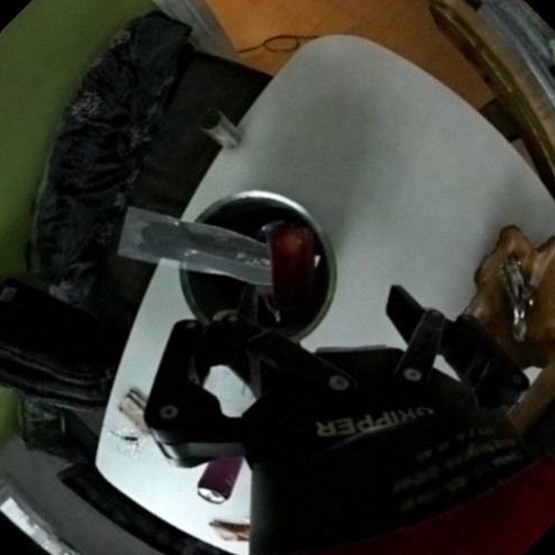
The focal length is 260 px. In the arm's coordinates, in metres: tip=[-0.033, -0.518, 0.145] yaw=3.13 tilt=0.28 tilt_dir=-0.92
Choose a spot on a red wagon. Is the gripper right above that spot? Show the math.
Red wagon: at (295, 250)
Going straight down, the gripper lands at: (321, 259)
Error right in the image ≈ -0.030 m
Error up in the image ≈ 0.016 m
Image right, in the arm's axes = (cos(yaw), sin(yaw)) = (cos(3.13), sin(3.13)) = (-1.000, 0.012)
Image up, in the arm's axes = (-sin(yaw), cos(yaw)) = (-0.012, -1.000)
Move = error right · image right + error up · image up = -0.030 · (-1.000, 0.012) + 0.016 · (-0.012, -1.000) = (0.030, -0.016) m
New position = tip + move = (-0.033, -0.518) + (0.030, -0.016) = (-0.003, -0.534) m
Length of the move = √(0.030² + (-0.016)²) = 0.034 m
Lined up (within 0.02 m)? 0.034 ≥ 0.02, so no
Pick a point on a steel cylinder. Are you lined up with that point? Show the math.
Steel cylinder: at (217, 120)
Going straight down, the gripper lands at: (321, 259)
Error right in the image ≈ -0.123 m
Error up in the image ≈ 0.176 m
Image right, in the arm's axes = (cos(yaw), sin(yaw)) = (cos(3.13), sin(3.13)) = (-1.000, 0.012)
Image up, in the arm's axes = (-sin(yaw), cos(yaw)) = (-0.012, -1.000)
Move = error right · image right + error up · image up = -0.123 · (-1.000, 0.012) + 0.176 · (-0.012, -1.000) = (0.121, -0.177) m
New position = tip + move = (-0.033, -0.518) + (0.121, -0.177) = (0.088, -0.695) m
Length of the move = √(0.121² + (-0.177)²) = 0.214 m
Lined up (within 0.02 m)? 0.214 ≥ 0.02, so no
